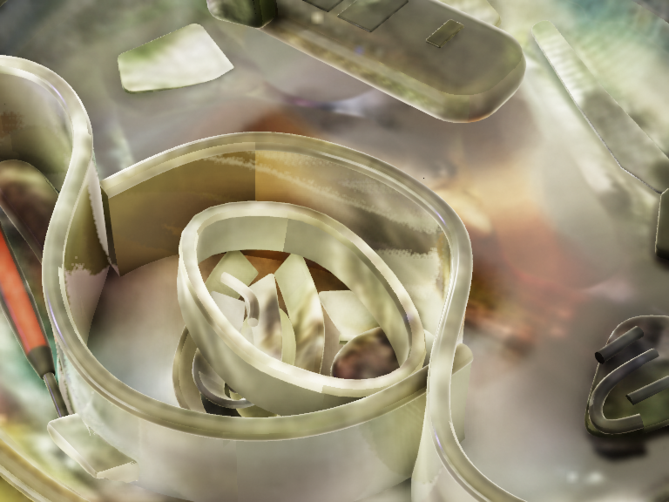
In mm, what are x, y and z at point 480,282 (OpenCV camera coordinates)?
(42, 9, 430)

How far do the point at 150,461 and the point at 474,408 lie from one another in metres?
0.089

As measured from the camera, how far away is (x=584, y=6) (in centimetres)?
49.3

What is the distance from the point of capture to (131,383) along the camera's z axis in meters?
0.394

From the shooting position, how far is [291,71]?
48.4 centimetres

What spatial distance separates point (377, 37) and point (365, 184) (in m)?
0.044

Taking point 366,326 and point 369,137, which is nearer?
point 366,326

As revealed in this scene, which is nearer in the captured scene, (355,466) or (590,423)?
(355,466)

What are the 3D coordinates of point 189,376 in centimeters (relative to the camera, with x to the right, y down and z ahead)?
(-3.8, 3.3, 38.9)

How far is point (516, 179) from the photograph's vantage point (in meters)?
0.458

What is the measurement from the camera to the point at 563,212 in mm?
446

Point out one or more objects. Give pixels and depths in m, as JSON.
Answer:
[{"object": "long thin strip", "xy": [628, 149], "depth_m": 0.458}, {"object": "small whitish block", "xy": [71, 437], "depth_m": 0.359}, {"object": "empty tape roll", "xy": [230, 347], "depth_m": 0.370}, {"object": "white green flat chip", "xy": [202, 56], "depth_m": 0.484}]

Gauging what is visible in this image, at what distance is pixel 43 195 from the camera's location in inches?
16.79

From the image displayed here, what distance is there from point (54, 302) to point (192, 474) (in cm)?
5.3

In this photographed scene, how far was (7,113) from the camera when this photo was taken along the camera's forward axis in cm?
43.1

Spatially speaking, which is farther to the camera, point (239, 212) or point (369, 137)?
point (369, 137)

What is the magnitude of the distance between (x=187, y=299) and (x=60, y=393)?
0.132ft

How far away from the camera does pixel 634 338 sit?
40.2cm
